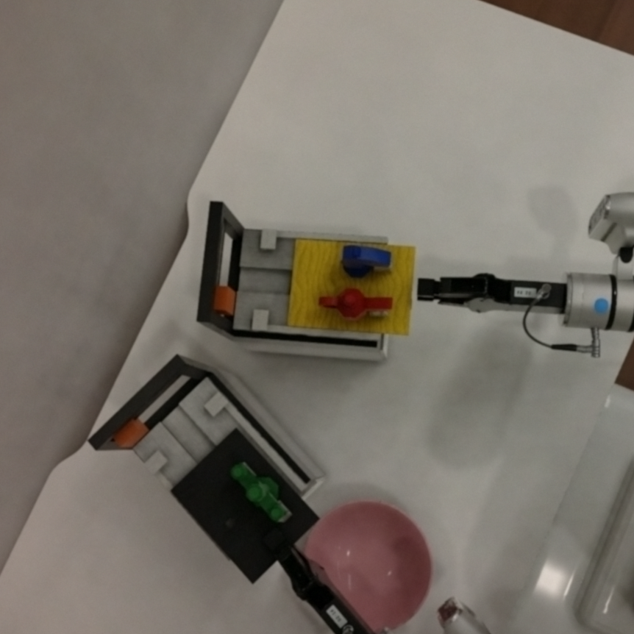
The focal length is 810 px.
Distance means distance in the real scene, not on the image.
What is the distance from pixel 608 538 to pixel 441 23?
869 millimetres

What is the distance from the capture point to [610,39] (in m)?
1.82

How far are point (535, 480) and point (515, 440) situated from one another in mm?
53

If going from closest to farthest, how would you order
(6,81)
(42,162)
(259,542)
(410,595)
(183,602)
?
1. (6,81)
2. (42,162)
3. (259,542)
4. (410,595)
5. (183,602)

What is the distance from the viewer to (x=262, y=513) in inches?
33.07

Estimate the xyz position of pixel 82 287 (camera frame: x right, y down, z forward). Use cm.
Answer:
(-27.0, -3.3, 92.9)

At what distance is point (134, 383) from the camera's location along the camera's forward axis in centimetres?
106.5

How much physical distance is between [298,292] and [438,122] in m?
0.35

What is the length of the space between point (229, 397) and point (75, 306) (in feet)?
0.69

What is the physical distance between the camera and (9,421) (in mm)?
901

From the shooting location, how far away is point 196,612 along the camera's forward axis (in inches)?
39.75

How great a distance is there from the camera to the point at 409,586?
3.149 feet

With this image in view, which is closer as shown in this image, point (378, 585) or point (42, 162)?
point (42, 162)

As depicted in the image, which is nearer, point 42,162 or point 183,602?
point 42,162

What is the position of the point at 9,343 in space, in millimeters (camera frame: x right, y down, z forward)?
(-317, 27, 831)

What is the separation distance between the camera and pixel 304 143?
1.09 meters

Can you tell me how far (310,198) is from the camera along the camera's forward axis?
1074 mm
